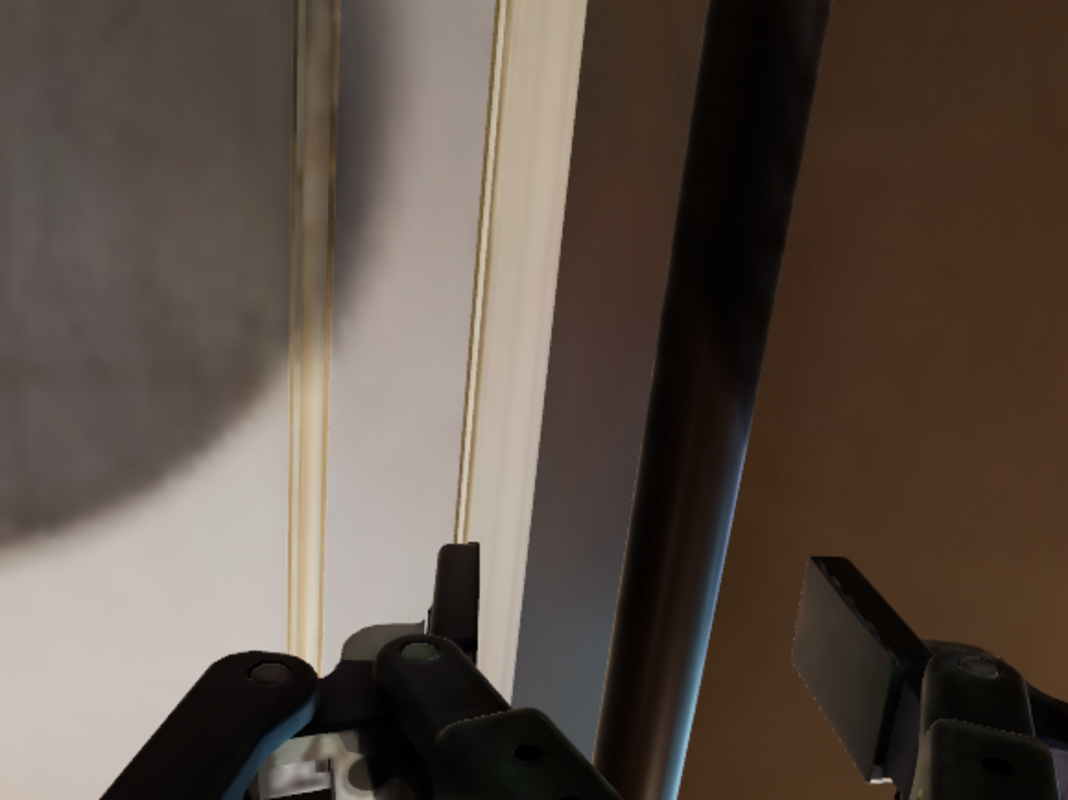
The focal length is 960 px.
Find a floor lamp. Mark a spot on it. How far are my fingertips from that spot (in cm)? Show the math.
Where the fingertips would meet: pixel (635, 588), depth ≈ 17.5 cm
Floor lamp: pixel (779, 4), depth ≈ 12.1 cm
Forward = object depth − fingertip depth = 12.1 − 17.5 = -5.4 cm
Right of the fingertips ≈ 1.0 cm
Down from the fingertips ≈ -7.7 cm
Straight-line distance = √(forward² + right² + down²) = √((-5.4)² + 1.0² + (-7.7)²) = 9.5 cm
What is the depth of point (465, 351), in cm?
55.6
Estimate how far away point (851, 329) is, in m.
0.649
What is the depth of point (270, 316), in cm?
46.3
